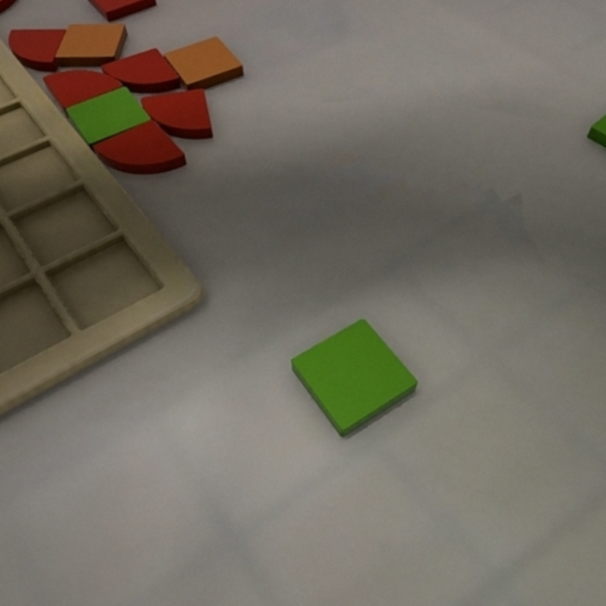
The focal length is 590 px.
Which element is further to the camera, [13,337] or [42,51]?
[42,51]

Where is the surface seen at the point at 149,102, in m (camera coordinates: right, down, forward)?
(-0.058, -0.077, 0.225)

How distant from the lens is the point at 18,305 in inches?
6.87

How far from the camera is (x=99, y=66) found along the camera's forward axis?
246mm

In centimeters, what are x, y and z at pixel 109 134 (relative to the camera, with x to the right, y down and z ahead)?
(-7.1, -6.1, 21.5)

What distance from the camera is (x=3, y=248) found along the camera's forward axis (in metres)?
0.19

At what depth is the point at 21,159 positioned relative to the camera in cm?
21.1

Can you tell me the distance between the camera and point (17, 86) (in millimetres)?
232

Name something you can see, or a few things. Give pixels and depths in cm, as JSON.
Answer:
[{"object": "red tile", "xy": [127, 3], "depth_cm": 26.6}, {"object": "orange square tile", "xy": [211, 69], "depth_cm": 23.6}, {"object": "green tile", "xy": [367, 382], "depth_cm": 15.5}]

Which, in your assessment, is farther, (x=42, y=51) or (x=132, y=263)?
(x=42, y=51)

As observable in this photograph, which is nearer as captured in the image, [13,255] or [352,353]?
[352,353]

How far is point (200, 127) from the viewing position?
0.22 meters

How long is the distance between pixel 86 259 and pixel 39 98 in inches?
3.35

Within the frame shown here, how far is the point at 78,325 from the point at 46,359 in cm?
1.4

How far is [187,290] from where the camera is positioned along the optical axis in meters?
0.17

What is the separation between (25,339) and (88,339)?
20 mm

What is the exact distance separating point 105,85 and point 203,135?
0.160 ft

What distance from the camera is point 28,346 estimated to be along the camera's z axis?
166mm
